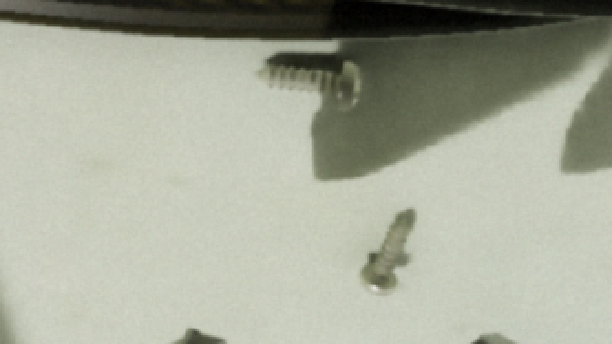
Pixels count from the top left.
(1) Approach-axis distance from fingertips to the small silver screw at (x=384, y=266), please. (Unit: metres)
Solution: 0.028 metres
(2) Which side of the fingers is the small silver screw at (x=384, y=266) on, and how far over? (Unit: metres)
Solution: 0.007 metres right
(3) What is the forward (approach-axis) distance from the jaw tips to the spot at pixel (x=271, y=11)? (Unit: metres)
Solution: 0.023 metres
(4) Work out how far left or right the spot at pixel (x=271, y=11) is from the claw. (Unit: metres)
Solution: 0.008 metres left
